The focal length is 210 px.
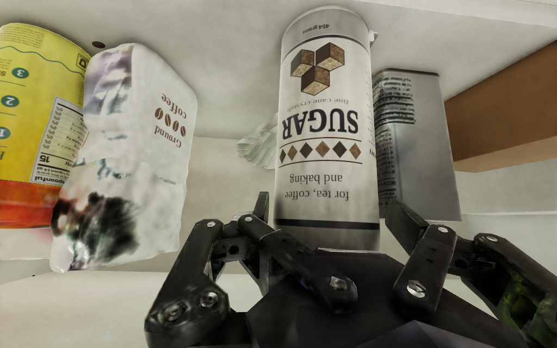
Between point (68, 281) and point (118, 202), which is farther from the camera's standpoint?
point (68, 281)

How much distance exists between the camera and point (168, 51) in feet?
0.681

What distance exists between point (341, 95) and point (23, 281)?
45.9 centimetres

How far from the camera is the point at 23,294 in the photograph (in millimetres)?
243

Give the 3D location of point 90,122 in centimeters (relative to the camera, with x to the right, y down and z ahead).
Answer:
(-17.2, -4.7, 19.3)

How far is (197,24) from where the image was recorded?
17.7 cm

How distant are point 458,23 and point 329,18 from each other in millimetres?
104

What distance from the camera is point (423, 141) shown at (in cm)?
19.9

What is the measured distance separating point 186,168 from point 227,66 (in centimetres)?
12.7

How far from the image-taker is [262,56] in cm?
20.8

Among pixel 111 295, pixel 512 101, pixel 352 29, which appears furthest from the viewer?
pixel 111 295

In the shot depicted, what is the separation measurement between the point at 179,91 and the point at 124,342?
0.779 ft

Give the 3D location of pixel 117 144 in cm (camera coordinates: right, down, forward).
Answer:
(-14.1, -2.6, 18.4)

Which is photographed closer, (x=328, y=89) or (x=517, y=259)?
(x=517, y=259)

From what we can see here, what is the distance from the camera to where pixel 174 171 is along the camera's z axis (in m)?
0.235

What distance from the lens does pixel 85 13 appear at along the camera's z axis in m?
0.171

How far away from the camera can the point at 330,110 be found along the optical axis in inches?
5.42

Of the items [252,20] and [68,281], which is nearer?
[252,20]

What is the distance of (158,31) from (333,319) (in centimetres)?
24.1

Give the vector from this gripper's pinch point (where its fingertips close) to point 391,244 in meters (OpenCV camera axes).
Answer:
(0.184, 0.118, 0.245)

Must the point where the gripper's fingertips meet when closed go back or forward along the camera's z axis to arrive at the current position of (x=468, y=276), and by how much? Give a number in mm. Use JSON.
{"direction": "back", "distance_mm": 64}

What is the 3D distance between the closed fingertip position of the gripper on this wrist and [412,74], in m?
0.162

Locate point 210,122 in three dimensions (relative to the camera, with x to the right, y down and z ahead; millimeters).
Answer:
(-116, -87, 359)

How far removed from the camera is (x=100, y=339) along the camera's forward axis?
16.5cm

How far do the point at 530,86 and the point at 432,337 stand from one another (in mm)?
272

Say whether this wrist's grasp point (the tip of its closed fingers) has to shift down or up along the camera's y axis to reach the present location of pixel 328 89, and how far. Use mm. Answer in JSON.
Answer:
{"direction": "up", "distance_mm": 76}

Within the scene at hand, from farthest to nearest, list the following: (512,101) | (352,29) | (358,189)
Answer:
(512,101)
(352,29)
(358,189)
